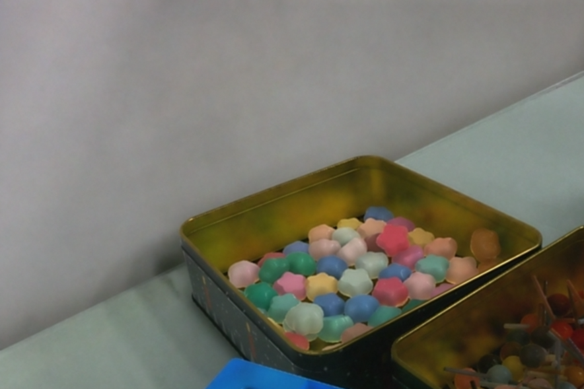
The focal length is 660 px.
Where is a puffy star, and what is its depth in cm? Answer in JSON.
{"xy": [306, 314], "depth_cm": 38.2}
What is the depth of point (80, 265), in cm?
46.2
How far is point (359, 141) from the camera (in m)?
0.60
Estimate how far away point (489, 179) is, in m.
0.57
